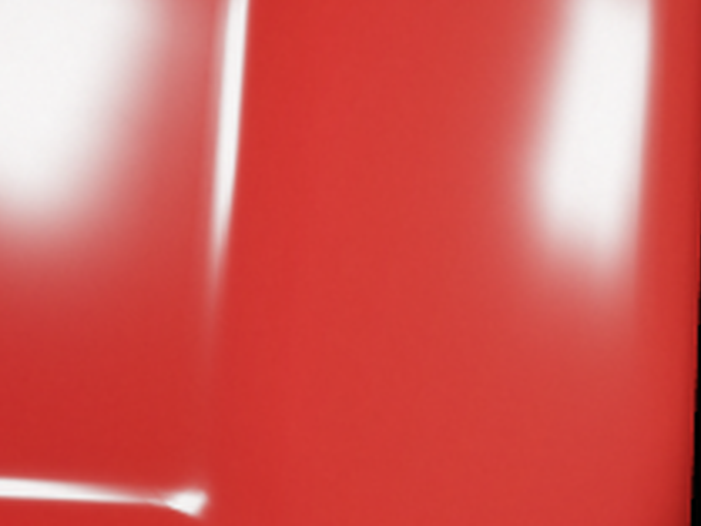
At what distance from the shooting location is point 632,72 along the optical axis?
0.170 metres

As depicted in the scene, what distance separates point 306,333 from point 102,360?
0.074ft

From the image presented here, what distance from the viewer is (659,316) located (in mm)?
164

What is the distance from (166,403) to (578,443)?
4.5cm

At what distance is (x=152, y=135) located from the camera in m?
0.189

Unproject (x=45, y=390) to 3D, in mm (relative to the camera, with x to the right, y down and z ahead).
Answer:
(-32, 13, 184)

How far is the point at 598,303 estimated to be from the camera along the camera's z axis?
0.546 ft

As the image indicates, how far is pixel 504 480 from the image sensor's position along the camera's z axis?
0.166m

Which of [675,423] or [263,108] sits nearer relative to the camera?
[675,423]

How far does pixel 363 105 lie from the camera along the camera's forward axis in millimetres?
180

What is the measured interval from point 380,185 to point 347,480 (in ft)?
0.099

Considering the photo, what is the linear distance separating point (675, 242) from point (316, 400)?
0.040 meters

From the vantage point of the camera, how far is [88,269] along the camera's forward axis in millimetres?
186

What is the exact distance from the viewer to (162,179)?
7.39 inches

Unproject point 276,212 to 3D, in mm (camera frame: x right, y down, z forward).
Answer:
(-8, -5, 184)

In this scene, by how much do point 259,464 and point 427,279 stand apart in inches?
1.02

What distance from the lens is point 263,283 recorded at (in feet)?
0.600

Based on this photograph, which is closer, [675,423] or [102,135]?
[675,423]

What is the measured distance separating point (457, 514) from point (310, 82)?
0.049m

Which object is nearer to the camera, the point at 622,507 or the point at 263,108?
the point at 622,507

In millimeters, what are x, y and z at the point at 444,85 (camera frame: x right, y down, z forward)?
(10, -18, 177)
